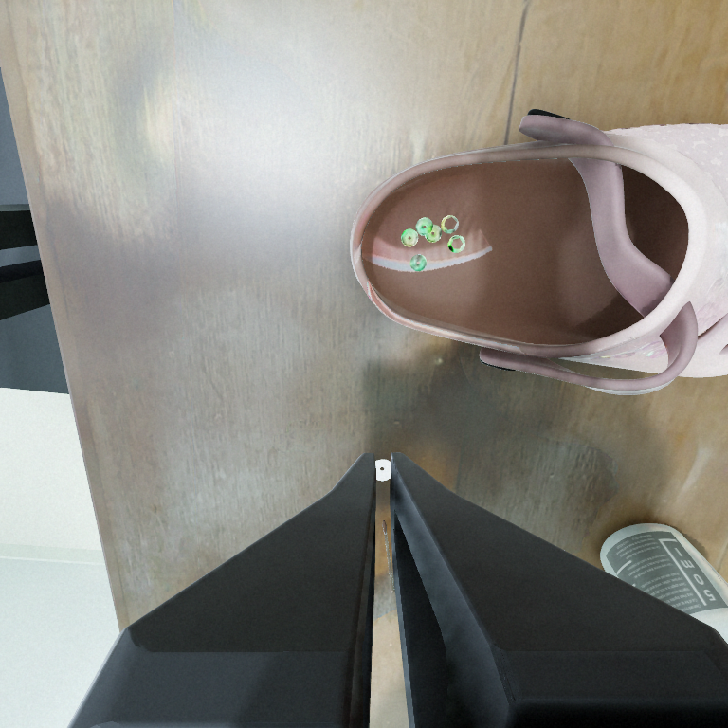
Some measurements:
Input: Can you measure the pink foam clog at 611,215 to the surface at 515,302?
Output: 4.6 centimetres
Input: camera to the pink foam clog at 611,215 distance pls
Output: 12.2 centimetres
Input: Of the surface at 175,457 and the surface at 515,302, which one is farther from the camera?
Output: the surface at 175,457
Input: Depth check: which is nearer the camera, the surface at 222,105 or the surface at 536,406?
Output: the surface at 222,105
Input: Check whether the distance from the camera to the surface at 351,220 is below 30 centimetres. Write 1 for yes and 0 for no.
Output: 1
